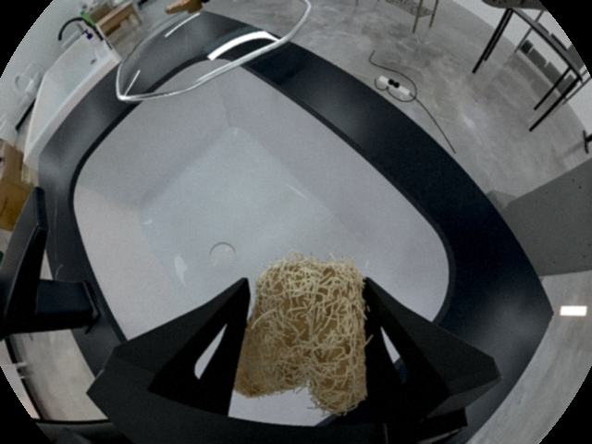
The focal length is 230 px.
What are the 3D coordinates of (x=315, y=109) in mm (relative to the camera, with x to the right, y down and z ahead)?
(20, -114, 210)

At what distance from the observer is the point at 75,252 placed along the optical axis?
0.188 metres

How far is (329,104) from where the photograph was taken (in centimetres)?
21.1

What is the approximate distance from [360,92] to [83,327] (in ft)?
1.365

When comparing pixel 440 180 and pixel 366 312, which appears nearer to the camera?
pixel 366 312

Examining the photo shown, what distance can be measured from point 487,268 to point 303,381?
205 millimetres

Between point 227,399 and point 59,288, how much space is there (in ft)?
0.720

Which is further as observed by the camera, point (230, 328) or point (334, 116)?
point (334, 116)

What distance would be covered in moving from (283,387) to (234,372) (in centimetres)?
2.4

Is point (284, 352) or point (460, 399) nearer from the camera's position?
point (460, 399)

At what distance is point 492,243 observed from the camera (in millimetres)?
169

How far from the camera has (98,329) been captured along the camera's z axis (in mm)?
165

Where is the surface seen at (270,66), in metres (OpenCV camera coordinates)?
(-0.031, -0.190, 0.231)

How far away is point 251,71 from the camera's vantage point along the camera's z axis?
240 mm

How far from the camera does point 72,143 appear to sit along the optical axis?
23.3 centimetres

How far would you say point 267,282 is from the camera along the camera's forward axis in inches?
3.74

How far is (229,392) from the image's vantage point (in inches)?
3.10

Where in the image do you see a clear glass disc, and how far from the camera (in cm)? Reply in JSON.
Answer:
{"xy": [183, 39], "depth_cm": 18.2}
